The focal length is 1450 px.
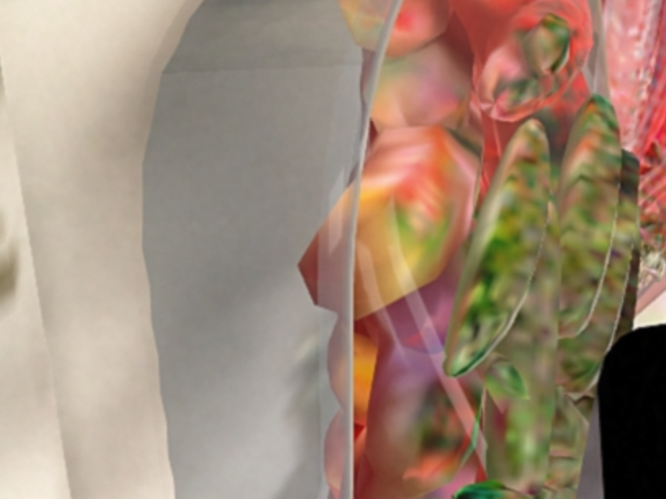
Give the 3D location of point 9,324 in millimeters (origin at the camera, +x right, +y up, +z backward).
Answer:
(-28, -7, -127)

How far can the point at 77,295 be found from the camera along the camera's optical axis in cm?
17.4

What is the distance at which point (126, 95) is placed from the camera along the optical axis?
16.6 cm

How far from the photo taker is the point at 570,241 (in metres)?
0.11

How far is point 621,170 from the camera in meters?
0.12

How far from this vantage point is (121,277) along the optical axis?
18.0 centimetres

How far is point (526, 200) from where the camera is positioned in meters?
0.10

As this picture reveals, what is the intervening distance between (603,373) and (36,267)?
0.499 ft

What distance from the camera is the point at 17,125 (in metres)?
0.15

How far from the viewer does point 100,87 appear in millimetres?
162

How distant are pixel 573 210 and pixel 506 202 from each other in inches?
0.43

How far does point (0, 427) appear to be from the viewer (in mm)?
133

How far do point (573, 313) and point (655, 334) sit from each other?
8.9 centimetres

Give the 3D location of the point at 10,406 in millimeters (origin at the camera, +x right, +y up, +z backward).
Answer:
(-29, -14, -133)

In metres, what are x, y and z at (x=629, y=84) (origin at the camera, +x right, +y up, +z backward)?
(0.051, 0.028, -0.249)
